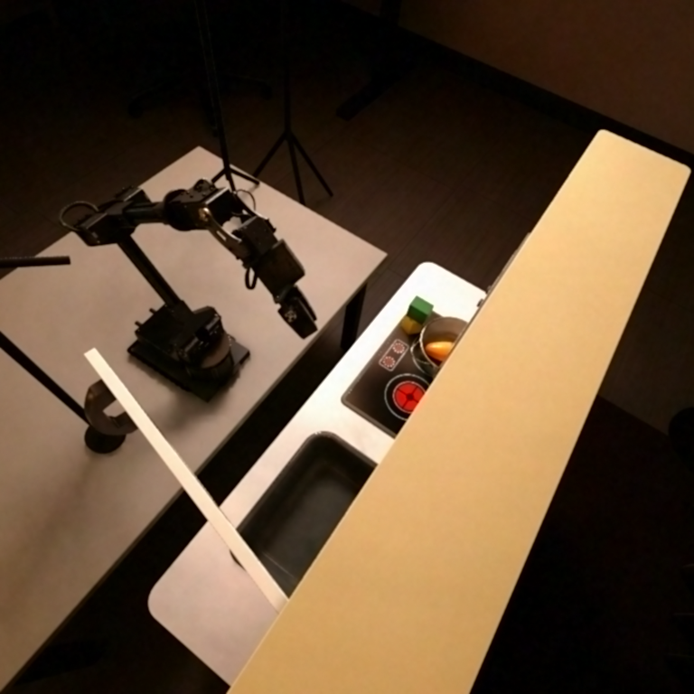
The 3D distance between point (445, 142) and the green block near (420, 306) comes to one hundred fifty-nine centimetres.
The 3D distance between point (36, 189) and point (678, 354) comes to two hundred forty-five centimetres.
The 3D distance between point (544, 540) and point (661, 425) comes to fifty-nine centimetres.
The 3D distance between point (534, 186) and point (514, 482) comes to one hundred ninety-seven centimetres.
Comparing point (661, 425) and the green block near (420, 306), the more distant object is point (661, 425).
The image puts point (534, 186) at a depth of two hundred centimetres.
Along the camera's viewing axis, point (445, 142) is two hundred ten centimetres out.
